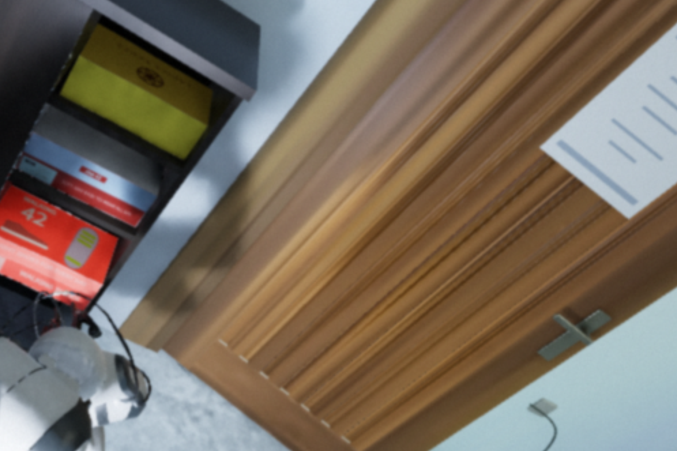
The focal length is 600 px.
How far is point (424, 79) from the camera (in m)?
1.480
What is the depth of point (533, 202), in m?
1.519
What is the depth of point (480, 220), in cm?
158.4
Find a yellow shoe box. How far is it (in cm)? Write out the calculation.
Position in the image: (149, 83)
Edge pixels: (77, 58), (205, 129)
Apparent size = sqrt((205 - 77)^2 + (129 - 58)^2) = 146 px
Physical size ≈ 28.5 cm
Distance from the camera = focal length * physical size / apparent size = 600 * 28.5 / 146 = 117.1 cm
